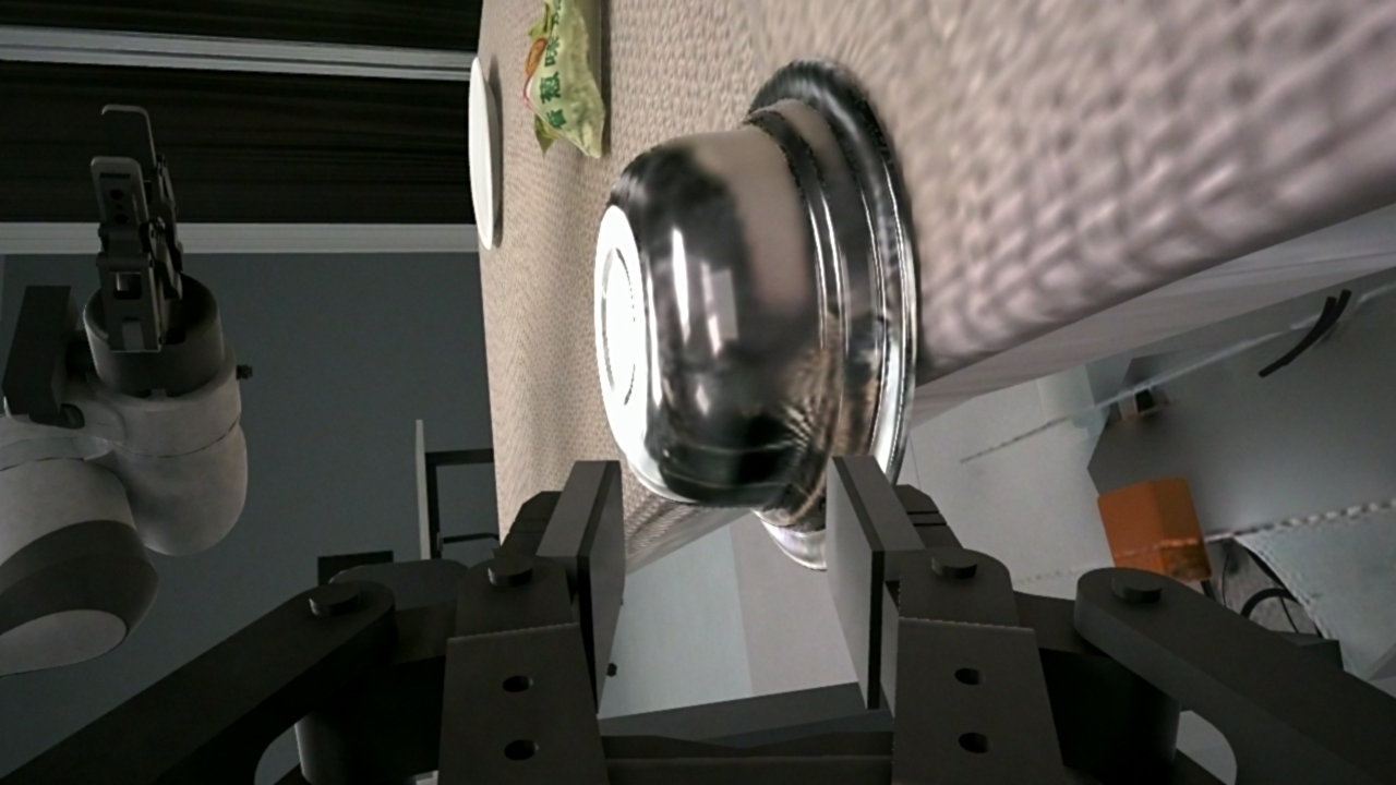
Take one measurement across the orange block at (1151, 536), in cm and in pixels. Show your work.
Physical size ≈ 9.6 cm
Edges: (1110, 548), (1199, 523)
Size in the image = √((1199 - 1110)² + (548 - 523)²) = 92 px
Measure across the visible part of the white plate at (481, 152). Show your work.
Physical size ≈ 16.2 cm
Edges: (484, 78), (484, 245)
Size in the image = 245 - 78 = 167 px
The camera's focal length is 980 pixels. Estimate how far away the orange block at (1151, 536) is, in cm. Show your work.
Depth = focal length · physical size / size in the image = 980 · 9.6 / 92 = 102.3 cm
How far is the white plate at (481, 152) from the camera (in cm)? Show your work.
Depth = focal length · physical size / size in the image = 980 · 16.2 / 167 = 95.1 cm
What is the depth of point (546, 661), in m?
0.09
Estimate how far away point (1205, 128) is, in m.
0.13
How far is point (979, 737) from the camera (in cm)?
7.5
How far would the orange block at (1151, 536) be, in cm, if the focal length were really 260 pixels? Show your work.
Depth = focal length · physical size / size in the image = 260 · 9.6 / 92 = 27.1 cm
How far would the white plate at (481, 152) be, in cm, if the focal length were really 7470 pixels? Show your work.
Depth = focal length · physical size / size in the image = 7470 · 16.2 / 167 = 724.6 cm
